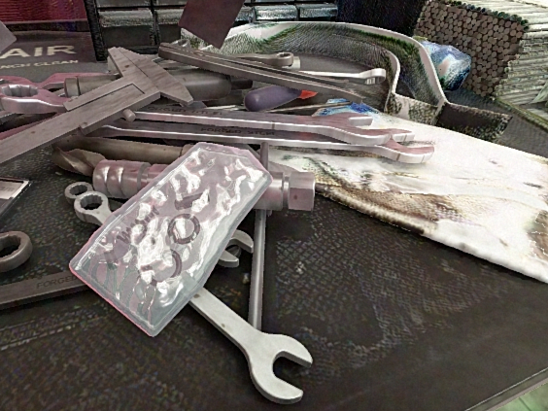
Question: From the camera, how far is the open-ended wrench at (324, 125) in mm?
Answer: 221

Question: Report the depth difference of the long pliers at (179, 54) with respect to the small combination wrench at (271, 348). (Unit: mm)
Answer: 113

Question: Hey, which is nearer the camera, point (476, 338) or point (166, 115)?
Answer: point (476, 338)

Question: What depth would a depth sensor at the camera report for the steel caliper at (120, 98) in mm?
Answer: 200

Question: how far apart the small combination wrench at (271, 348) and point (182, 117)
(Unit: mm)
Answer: 149

